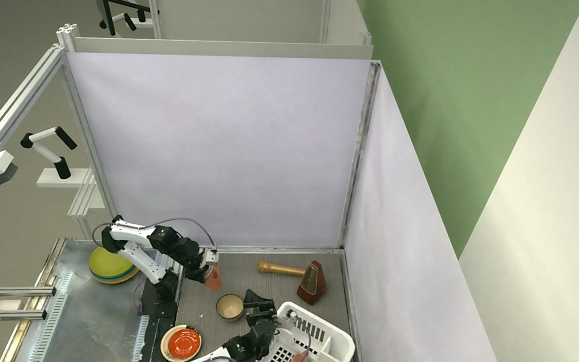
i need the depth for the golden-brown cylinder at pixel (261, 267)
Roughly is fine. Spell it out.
One hundred ninety-three centimetres.

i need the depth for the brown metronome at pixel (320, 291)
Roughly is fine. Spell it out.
One hundred eighty-five centimetres.

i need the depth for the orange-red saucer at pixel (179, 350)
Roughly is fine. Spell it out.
One hundred sixty-seven centimetres.

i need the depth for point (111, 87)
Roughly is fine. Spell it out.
One hundred fifty-four centimetres.

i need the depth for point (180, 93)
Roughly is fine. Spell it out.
One hundred fifty-six centimetres.

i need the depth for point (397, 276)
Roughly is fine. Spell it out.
One hundred twenty-eight centimetres.

